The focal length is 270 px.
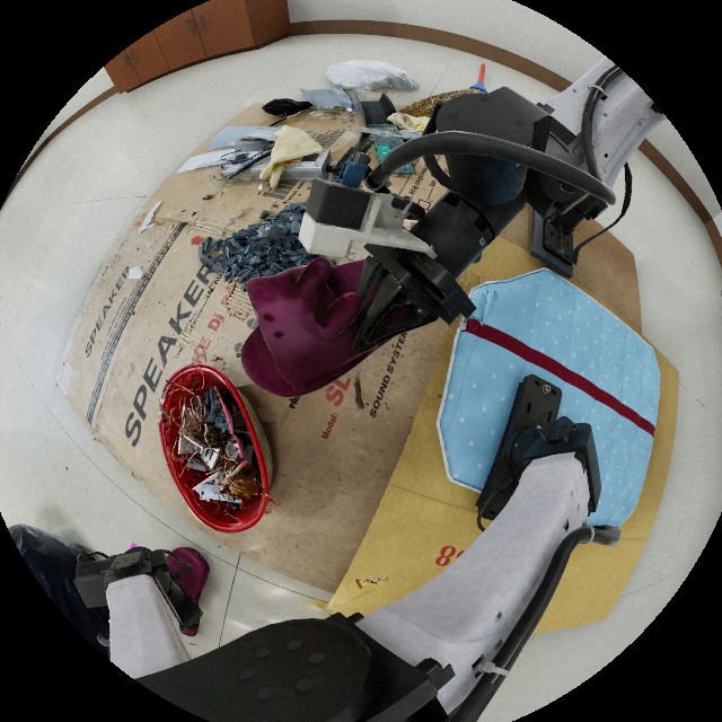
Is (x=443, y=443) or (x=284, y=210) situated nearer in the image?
(x=443, y=443)

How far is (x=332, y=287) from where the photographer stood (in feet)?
0.925

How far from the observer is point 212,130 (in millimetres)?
500

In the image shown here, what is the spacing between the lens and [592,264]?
41.2cm

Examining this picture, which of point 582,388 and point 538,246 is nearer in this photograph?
point 582,388

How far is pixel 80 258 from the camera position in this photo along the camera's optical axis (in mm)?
417

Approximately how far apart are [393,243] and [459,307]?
7.1 centimetres

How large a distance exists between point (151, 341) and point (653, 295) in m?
1.191

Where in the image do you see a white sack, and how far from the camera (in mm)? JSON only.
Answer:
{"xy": [372, 73], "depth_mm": 487}

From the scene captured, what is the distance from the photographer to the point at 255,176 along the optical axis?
0.416m

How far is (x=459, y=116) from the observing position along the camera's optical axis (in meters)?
0.101

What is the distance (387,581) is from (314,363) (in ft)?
1.078

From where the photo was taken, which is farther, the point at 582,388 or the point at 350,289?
the point at 582,388

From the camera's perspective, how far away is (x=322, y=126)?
18.75 inches

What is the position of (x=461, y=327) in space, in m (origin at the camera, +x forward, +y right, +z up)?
(0.365, 0.144, 0.047)

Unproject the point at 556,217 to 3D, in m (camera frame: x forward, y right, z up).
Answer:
(0.342, 0.347, 0.255)

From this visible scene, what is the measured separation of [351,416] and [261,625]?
1.357ft

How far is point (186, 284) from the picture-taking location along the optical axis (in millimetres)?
386
